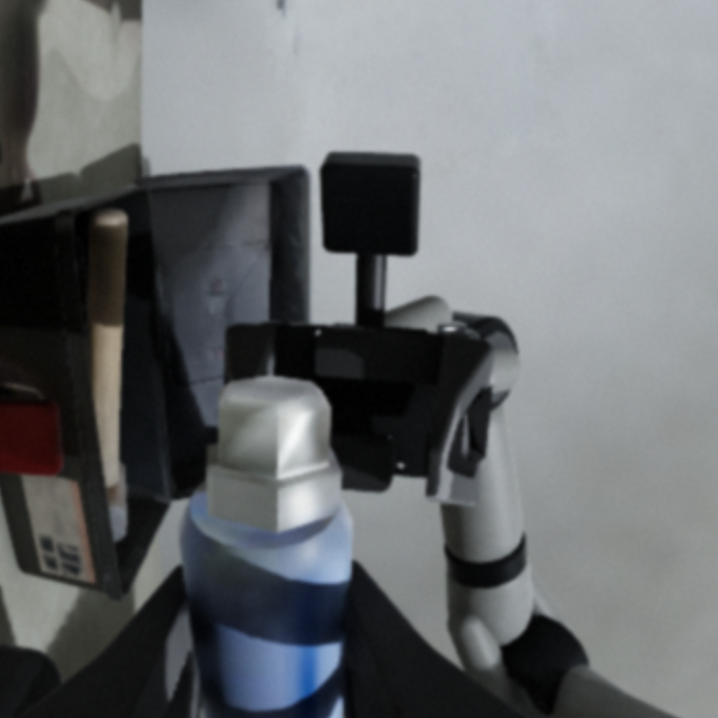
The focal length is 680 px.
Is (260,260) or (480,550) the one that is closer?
(480,550)

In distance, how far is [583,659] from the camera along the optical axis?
1.664 feet

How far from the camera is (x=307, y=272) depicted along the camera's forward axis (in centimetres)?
69.9

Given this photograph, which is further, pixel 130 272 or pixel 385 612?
pixel 130 272

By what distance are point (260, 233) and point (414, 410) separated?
0.460 metres

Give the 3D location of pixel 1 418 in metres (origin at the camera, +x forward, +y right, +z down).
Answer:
(0.444, -0.257, 0.040)

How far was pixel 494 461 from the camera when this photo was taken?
454mm

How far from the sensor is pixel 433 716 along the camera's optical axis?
0.062 m

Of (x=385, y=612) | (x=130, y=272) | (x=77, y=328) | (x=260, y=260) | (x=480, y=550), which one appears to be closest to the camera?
(x=385, y=612)

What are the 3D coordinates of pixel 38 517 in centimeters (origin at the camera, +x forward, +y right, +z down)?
(50.1, -26.0, 12.6)

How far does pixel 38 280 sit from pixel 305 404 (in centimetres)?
40.8

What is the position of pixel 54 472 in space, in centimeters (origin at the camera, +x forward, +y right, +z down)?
(46.5, -22.4, 8.1)

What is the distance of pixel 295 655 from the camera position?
92mm

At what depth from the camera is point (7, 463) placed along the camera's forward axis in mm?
461

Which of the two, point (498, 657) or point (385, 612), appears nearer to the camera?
point (385, 612)

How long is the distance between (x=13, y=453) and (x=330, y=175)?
335 millimetres

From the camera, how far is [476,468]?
26.3 cm

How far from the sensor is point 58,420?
0.454m

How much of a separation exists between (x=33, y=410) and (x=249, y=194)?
13.65 inches

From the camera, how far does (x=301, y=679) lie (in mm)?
95

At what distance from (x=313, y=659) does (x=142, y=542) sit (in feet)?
1.828

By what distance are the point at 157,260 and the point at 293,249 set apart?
14.1 centimetres

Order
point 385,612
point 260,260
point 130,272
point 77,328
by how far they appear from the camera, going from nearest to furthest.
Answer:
point 385,612
point 77,328
point 130,272
point 260,260
